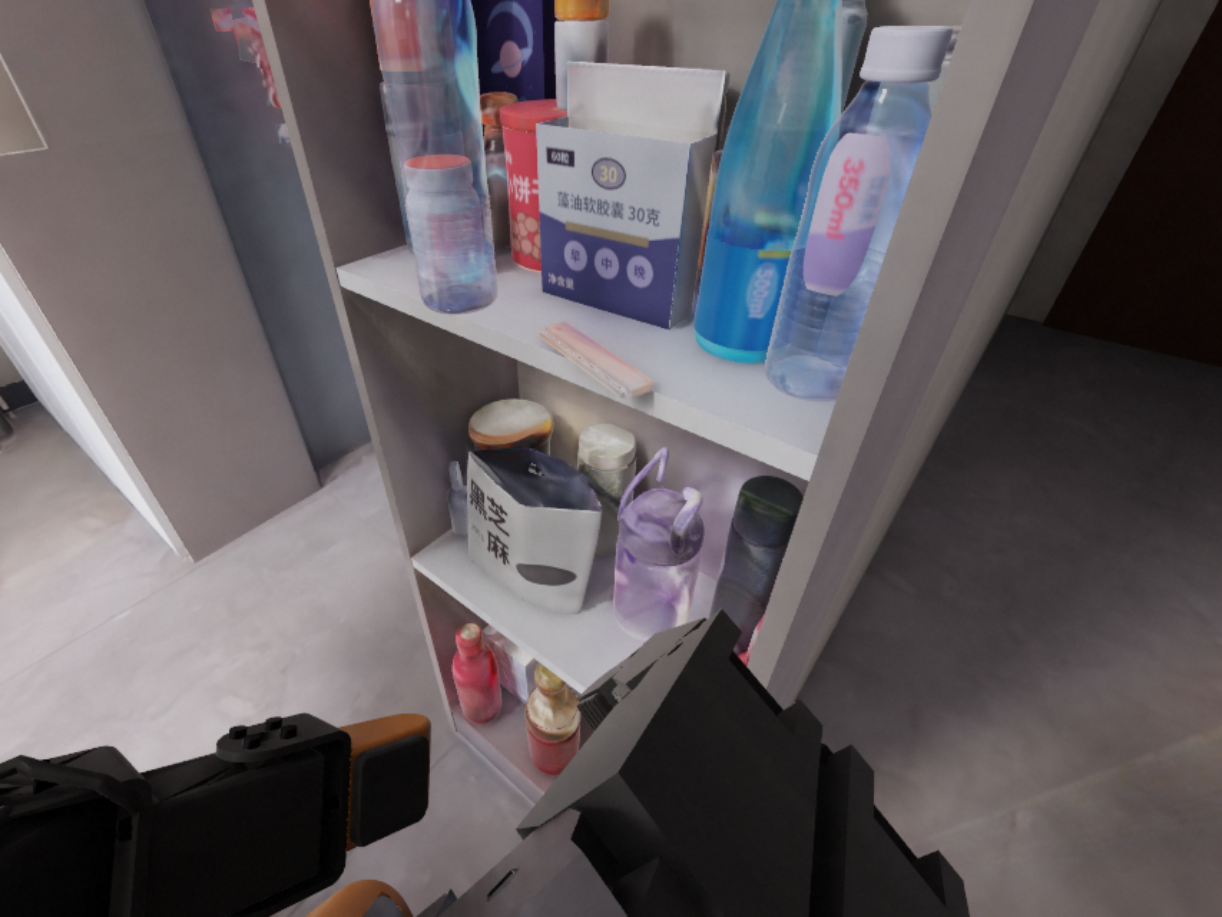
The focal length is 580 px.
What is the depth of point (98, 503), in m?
1.570
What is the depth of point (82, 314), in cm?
103.7
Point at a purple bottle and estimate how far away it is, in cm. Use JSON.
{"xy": [661, 556], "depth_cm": 56.4}
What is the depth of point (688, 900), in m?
0.054
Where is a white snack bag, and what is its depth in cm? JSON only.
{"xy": [509, 517], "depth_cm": 63.5}
